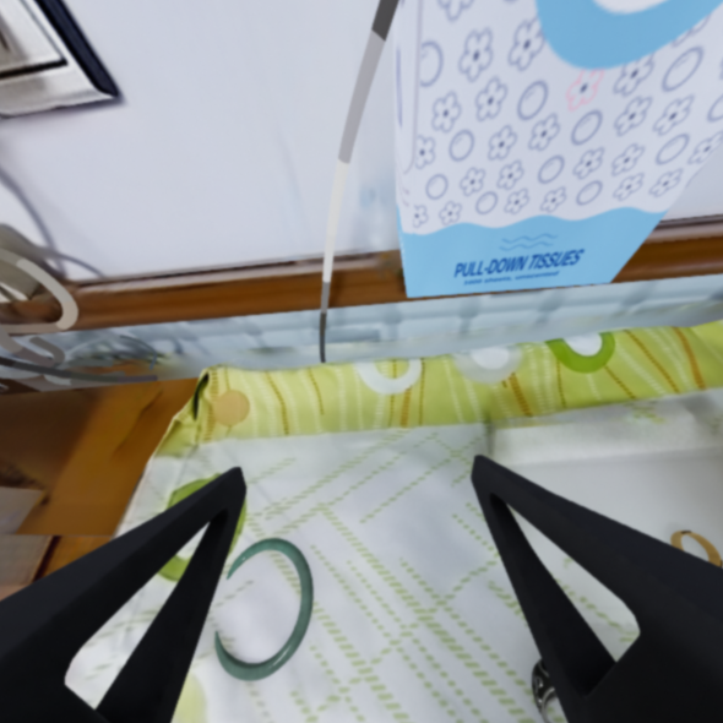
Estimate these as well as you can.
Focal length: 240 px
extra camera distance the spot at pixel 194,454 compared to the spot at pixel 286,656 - 78 millimetres
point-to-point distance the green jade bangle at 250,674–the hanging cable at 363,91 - 305 millimetres
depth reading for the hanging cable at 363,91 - 95 millimetres
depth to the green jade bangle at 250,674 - 140 millimetres
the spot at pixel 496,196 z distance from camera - 130 millimetres
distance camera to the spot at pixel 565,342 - 239 millimetres
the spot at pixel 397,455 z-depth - 210 millimetres
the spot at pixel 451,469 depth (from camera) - 199 millimetres
